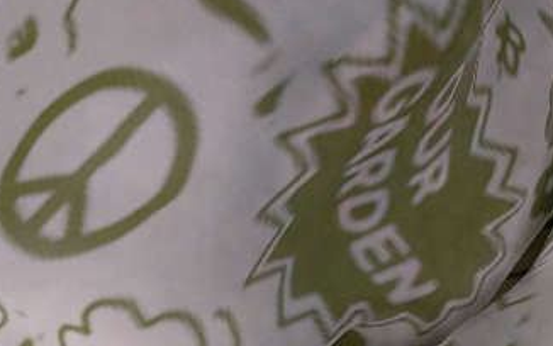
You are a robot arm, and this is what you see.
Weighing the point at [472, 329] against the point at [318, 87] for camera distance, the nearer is the point at [318, 87].
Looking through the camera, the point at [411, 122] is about 130 mm away.
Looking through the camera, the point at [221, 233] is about 137 mm away.
